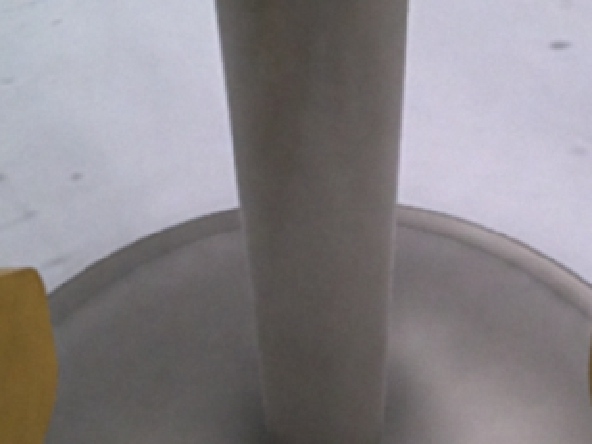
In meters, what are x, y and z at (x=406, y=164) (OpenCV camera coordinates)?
(0.030, -0.016, 0.207)

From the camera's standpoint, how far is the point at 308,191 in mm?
80

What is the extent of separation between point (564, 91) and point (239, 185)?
6.77 inches

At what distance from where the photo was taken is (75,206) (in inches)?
7.84

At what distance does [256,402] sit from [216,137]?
0.10 m

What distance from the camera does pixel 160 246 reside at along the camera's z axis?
7.20 inches

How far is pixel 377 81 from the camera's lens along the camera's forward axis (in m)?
0.07

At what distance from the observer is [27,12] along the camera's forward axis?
10.92 inches

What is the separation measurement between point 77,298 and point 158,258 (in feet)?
0.06

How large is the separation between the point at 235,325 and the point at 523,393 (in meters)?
0.05

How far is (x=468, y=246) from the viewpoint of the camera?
0.18 m

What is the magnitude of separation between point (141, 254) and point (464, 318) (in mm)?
77

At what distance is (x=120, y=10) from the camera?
27.7cm

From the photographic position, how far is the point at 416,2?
275 mm

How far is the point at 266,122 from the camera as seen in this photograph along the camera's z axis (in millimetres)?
75

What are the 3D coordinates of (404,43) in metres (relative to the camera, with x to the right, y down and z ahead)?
(0.011, -0.018, 0.075)

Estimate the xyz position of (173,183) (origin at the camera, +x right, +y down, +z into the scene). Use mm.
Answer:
(-32, -10, 204)
